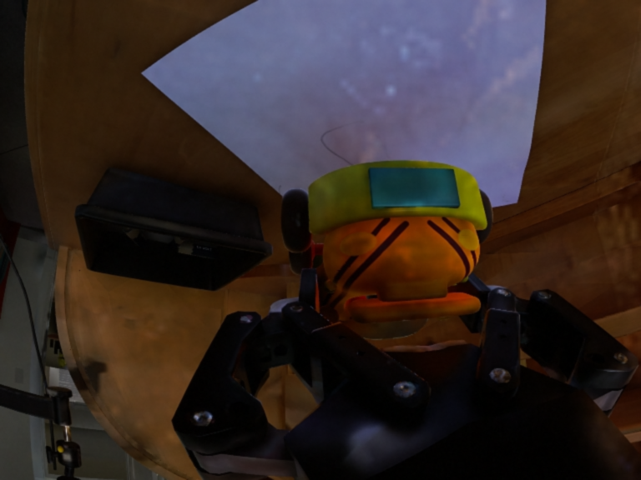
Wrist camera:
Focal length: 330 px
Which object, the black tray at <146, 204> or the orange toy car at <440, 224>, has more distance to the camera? The black tray.
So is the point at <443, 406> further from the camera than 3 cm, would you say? Yes.
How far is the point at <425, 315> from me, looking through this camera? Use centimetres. 10.3 cm.
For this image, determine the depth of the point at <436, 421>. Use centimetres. 6.6 cm.
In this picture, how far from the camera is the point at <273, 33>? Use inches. 5.4 in.
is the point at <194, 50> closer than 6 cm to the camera No.
